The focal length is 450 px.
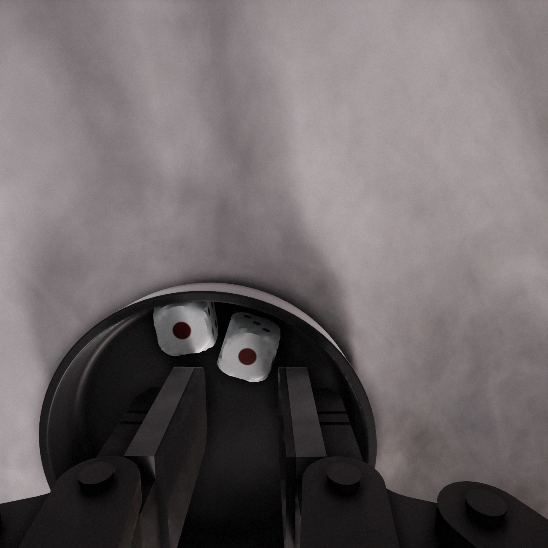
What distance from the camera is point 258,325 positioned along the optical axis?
10.7 cm

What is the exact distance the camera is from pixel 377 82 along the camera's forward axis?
0.334ft

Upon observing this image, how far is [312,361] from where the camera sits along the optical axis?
117 mm

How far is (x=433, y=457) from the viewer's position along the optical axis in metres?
0.13

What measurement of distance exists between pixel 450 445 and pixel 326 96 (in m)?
0.10

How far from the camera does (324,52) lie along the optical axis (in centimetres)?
10.0

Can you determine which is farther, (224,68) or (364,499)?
(224,68)

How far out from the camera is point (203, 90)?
10.3 centimetres

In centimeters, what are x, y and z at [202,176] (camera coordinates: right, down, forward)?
(-1.7, -2.3, 10.7)

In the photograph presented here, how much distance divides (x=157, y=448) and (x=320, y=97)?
3.15 inches

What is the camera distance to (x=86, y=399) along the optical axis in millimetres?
120

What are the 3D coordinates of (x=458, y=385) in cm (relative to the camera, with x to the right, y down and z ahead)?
(4.9, 3.0, 12.0)

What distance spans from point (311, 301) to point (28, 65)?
0.09 m

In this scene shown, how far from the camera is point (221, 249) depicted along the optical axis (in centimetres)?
11.2

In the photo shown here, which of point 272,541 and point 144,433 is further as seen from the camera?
point 272,541

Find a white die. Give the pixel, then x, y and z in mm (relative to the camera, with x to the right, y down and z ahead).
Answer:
(200, 322), at (-17, 11, 102)

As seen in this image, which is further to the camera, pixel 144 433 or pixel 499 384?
pixel 499 384

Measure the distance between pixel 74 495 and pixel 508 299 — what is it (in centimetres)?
10.5
